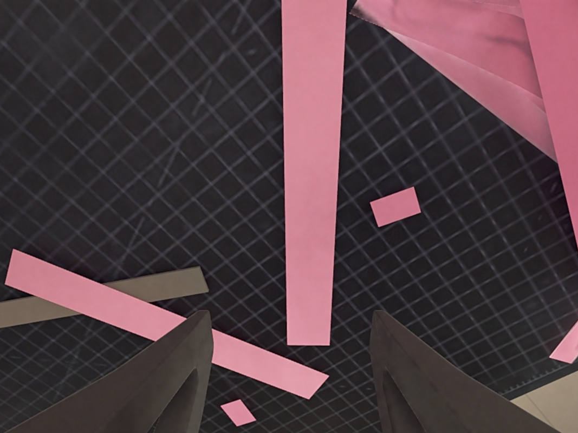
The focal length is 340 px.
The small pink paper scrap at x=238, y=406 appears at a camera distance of 183 mm.
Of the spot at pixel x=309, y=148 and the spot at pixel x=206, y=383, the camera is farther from the spot at pixel x=309, y=148.
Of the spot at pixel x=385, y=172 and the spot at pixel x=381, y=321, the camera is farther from the spot at pixel x=385, y=172.
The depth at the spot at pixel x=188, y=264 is 150 mm.
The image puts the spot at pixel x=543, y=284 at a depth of 148 mm.
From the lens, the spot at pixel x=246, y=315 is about 161 mm away.
